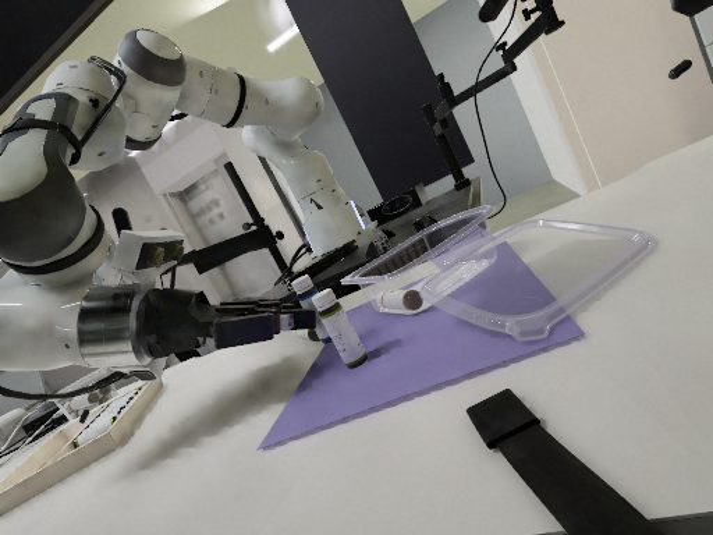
Input: Roughly how much farther back than the surface at (293, 439) is the box at (57, 466)?
Output: 19.9 centimeters.
Input: How far is the bottle at (358, 357) from where the picture was taken?
Output: 39.3 centimeters.
Input: So is the clear plastic container at (463, 254) further from the camera than 20 centimeters, would you say?
Output: Yes.
Input: The surface at (34, 126) is further than the surface at (128, 254) by how much?
Output: 6.4 centimeters.
Input: Is the distance from the camera to the surface at (295, 152) smaller than the distance from the camera to the surface at (346, 339)?
Output: No.
Input: Camera-to-surface at (48, 330) range?
Output: 39.4 centimeters.
Input: How far is the surface at (50, 257) from me, looking through this camera?
Output: 40.1 centimeters.
Input: need distance the clear plastic container at (463, 254) to the bottle at (358, 357)
Output: 15.3 centimeters.
